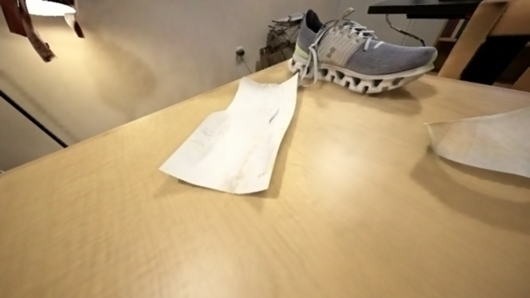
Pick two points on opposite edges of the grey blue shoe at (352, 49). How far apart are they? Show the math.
True size ≈ 23.6 cm
Edge pixels: (298, 35), (429, 70)
Size in pixels = √((429 - 298)² + (70 - 35)²) = 136 px
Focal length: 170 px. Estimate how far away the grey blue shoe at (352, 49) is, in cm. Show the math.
Depth = focal length × true size / size in pixels = 170 × 23.6 / 136 = 29.5 cm
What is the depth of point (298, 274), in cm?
12.9
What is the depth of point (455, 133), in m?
0.162
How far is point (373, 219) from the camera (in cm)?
15.2
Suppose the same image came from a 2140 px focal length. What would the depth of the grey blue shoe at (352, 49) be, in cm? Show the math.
Depth = focal length × true size / size in pixels = 2140 × 23.6 / 136 = 371.4 cm
